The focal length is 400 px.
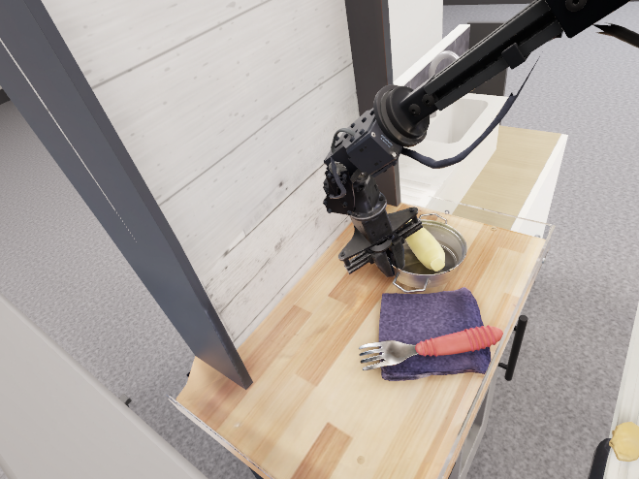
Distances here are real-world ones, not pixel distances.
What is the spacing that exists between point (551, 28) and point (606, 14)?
2.5 centimetres

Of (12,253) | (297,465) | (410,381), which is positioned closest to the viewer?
(297,465)

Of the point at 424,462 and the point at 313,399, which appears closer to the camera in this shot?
the point at 424,462

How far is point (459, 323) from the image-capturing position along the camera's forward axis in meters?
0.427

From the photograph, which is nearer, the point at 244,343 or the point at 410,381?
the point at 410,381

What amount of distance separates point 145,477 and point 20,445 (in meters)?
0.061

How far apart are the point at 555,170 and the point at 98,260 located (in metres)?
1.626

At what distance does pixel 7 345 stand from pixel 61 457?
83mm

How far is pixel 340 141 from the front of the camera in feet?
1.158

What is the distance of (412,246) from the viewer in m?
0.496

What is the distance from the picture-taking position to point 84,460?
0.506 feet

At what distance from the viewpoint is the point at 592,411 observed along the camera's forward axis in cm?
88.8

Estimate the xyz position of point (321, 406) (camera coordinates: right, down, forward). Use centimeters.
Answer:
(0.3, 16.5, 39.6)

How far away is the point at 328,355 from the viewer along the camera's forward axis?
437 millimetres

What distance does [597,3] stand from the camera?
0.629ft

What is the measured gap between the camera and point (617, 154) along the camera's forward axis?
5.026 feet

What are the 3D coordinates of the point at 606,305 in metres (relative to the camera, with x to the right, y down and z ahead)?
(0.777, 0.180, 1.074)
